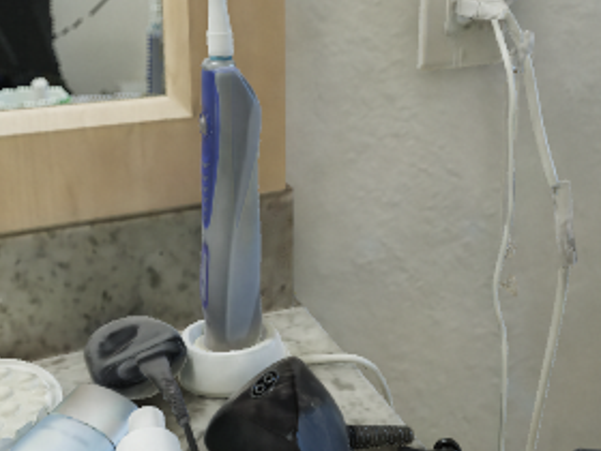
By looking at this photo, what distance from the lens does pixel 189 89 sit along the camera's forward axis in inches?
15.18

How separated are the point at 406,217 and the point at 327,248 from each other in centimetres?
6.3

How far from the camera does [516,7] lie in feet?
1.571

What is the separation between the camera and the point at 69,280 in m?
0.399

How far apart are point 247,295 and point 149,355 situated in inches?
2.34

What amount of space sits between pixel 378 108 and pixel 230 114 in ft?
0.517

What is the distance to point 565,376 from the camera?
0.637 meters

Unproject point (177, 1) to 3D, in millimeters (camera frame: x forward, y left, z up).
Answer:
(368, 68, 123)

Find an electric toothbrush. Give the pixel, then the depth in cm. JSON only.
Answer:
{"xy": [230, 248], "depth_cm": 36.0}

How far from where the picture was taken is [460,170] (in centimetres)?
51.1

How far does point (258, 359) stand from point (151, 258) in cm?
8.9

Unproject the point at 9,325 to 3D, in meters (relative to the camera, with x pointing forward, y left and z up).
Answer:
(0.394, 0.164, -0.055)

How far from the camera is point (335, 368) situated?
16.19 inches

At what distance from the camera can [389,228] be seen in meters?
0.504

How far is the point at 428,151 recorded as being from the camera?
1.618 ft

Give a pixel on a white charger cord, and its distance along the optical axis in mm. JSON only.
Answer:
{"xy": [488, 3], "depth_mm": 426}
